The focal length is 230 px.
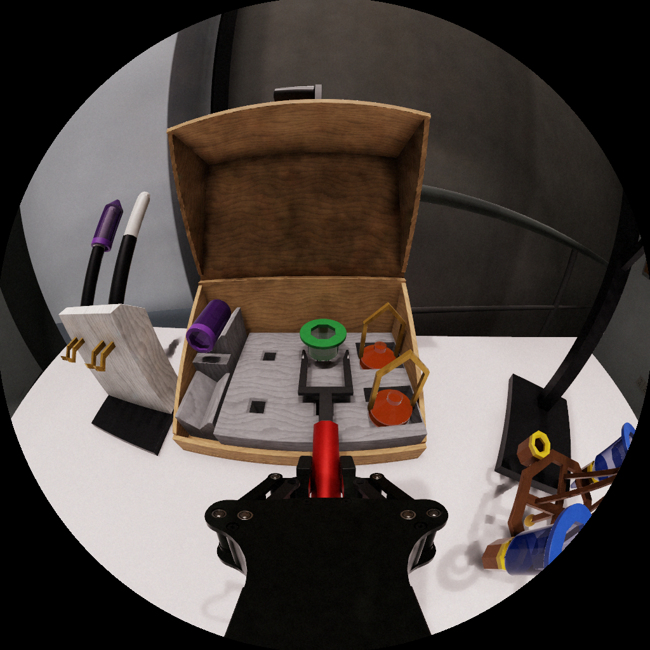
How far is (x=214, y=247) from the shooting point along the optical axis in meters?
0.218

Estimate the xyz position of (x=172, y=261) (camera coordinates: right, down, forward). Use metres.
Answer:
(-0.339, -0.142, 0.412)

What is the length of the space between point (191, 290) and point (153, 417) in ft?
1.173

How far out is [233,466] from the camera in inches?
6.47

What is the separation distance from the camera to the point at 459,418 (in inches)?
7.99

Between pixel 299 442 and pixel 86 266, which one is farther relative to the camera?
pixel 86 266

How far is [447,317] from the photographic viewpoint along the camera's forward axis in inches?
30.83

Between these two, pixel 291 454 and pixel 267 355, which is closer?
pixel 291 454

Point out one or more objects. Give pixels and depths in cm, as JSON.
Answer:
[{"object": "chandelier", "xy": [537, 461], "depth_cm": 9.4}, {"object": "hanging stand", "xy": [536, 416], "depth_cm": 17.1}, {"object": "green flanged cylinder", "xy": [325, 343], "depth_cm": 19.7}, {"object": "purple hollow cylinder", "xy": [210, 319], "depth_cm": 19.0}, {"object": "rack", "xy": [130, 344], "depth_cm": 14.2}, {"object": "fork", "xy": [324, 431], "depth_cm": 13.6}]

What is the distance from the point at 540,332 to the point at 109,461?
58.79 inches

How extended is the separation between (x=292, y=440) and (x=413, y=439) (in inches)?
3.76

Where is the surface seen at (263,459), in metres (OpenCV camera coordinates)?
(-0.052, 0.113, 0.163)

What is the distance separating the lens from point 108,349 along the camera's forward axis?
0.129 meters

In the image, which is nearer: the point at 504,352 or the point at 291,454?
the point at 291,454

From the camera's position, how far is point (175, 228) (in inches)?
14.70

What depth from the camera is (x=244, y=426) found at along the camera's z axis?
6.25 inches

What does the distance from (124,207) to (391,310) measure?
1.899ft

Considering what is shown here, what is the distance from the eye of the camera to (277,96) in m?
0.121
